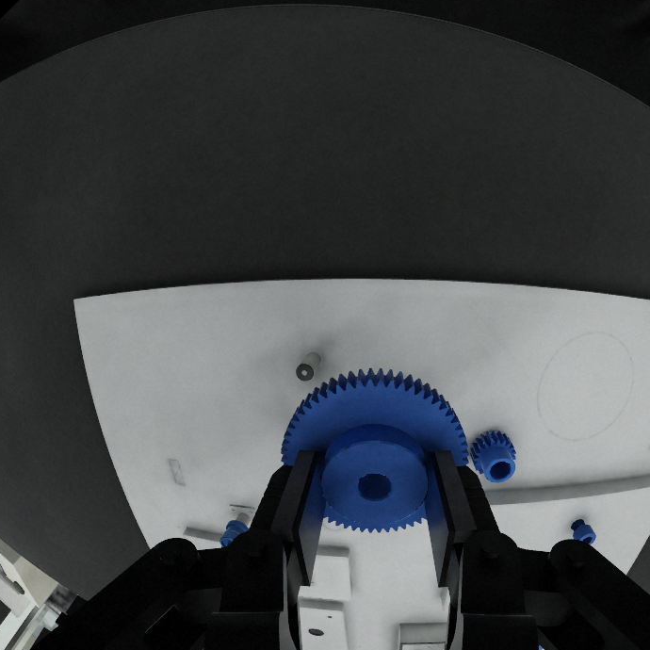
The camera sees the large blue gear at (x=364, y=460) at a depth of 9.6 cm.
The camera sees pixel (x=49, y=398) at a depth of 21.9 cm.
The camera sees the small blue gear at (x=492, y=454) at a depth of 14.4 cm.
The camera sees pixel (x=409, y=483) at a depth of 9.6 cm.
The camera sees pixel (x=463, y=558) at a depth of 5.5 cm.
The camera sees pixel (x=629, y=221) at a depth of 12.8 cm.
